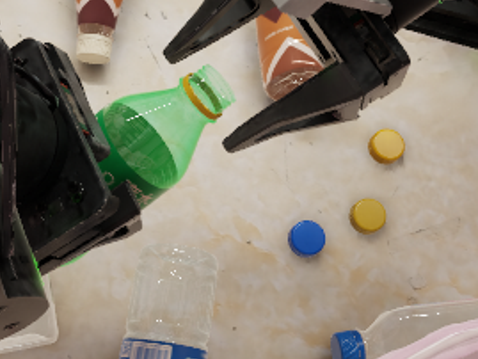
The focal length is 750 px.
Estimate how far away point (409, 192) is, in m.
0.644
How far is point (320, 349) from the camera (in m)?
0.599
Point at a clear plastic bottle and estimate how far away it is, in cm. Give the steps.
Location: (169, 285)
Edges: (122, 339), (207, 355)
Span in the image = √((207 - 122)² + (355 - 339)²) = 86 px
Actual span ≈ 6.2 cm
Distance from the camera = focal length × actual span / span in the image = 750 × 6.2 / 86 = 54.1 cm
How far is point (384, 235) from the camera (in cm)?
63.1
